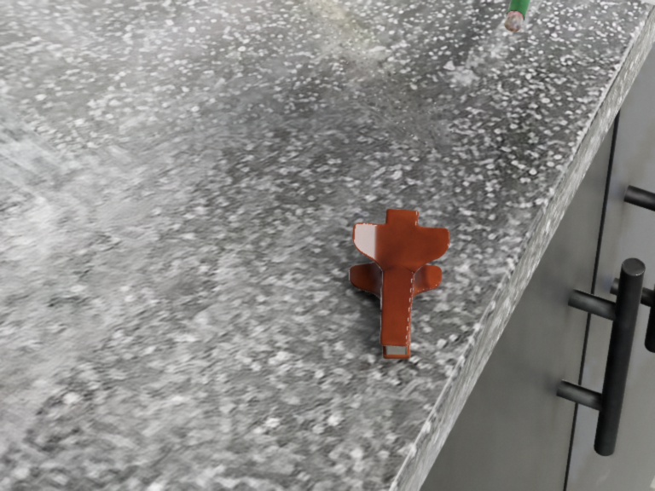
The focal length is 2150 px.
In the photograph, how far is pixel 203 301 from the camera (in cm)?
86.0

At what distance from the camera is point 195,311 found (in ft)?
2.81

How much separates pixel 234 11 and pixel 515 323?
189mm

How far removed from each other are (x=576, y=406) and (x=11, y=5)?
0.42 meters

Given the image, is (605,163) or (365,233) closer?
(365,233)

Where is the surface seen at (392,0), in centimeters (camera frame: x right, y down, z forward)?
(3.0, -11.1, 97.3)

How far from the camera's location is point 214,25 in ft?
3.16

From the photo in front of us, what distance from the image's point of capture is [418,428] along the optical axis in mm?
819

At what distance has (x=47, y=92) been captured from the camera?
3.070ft

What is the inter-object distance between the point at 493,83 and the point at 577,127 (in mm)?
44

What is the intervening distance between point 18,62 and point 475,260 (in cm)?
22.8

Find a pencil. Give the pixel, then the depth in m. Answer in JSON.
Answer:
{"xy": [515, 15], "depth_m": 0.874}

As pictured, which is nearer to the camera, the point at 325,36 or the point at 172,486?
the point at 172,486

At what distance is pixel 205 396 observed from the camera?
82.9 cm

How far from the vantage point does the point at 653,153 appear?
3.823 ft

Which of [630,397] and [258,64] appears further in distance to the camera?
[630,397]

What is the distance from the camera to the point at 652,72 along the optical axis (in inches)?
42.42

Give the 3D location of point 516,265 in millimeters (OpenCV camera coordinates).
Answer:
(77, 8, 874)
